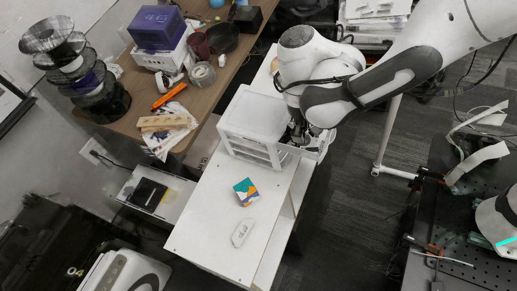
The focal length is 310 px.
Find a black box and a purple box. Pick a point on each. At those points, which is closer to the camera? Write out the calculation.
Black box: at (249, 15), depth ≈ 147.3 cm
Purple box: at (154, 19), depth ≈ 128.1 cm
Comparison: 128.1 < 147.3
Closer to the camera: purple box
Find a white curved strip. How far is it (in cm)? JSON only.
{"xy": [474, 156], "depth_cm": 83.2}
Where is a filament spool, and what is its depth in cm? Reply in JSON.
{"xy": [55, 45], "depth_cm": 103.5}
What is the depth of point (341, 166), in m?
1.86
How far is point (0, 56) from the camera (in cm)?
115.4
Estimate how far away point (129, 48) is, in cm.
162.1
